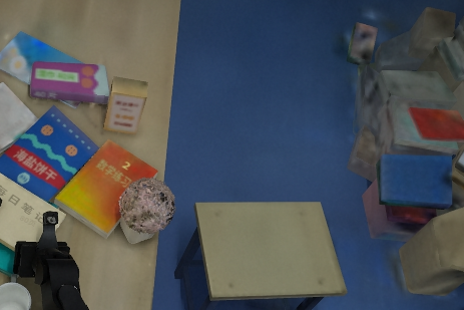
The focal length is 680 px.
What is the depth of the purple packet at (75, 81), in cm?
179.3
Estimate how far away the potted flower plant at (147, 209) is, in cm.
154.2
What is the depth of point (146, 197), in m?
1.483
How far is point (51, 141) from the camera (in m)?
1.693
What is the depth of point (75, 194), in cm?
162.2
